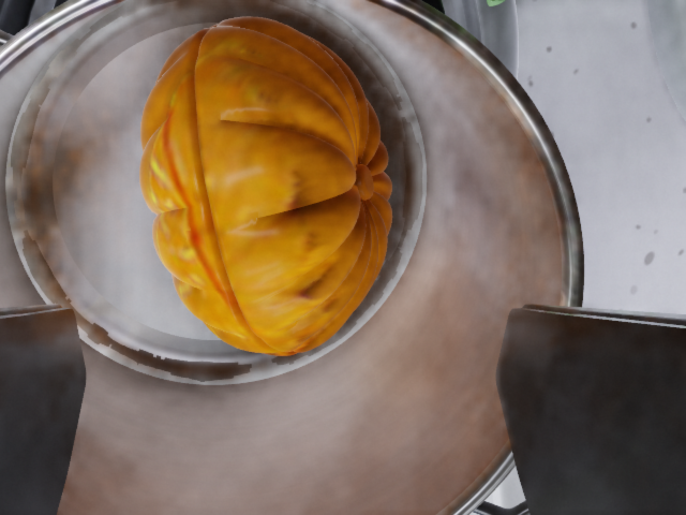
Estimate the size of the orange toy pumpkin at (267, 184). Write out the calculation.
True span ≈ 5.4 cm
Edge pixels: (228, 19), (306, 350)
Span in the image = √((306 − 228)² + (350 − 19)²) = 340 px
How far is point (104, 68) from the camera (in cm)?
17.4
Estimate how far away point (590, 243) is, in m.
0.22
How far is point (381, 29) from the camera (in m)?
0.15
